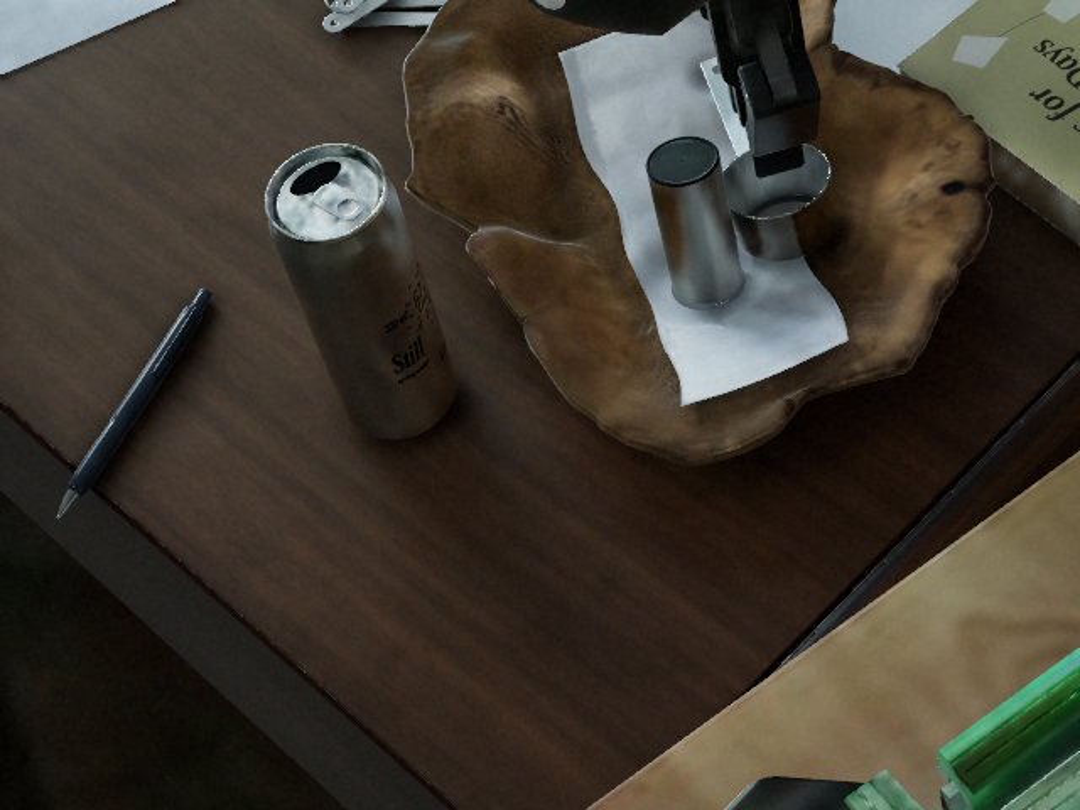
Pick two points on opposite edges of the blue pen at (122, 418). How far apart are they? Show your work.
Physical size ≈ 13.9 cm
Edge pixels: (56, 519), (209, 290)
Size in pixels = √((209 - 56)² + (519 - 290)²) = 275 px
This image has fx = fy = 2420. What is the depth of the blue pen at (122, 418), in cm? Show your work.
Depth = focal length · physical size / size in pixels = 2420 · 13.9 / 275 = 122.3 cm
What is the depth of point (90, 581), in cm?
159.6
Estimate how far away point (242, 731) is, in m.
1.515
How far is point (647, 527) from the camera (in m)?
1.080
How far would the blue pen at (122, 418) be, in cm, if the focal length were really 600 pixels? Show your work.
Depth = focal length · physical size / size in pixels = 600 · 13.9 / 275 = 30.3 cm
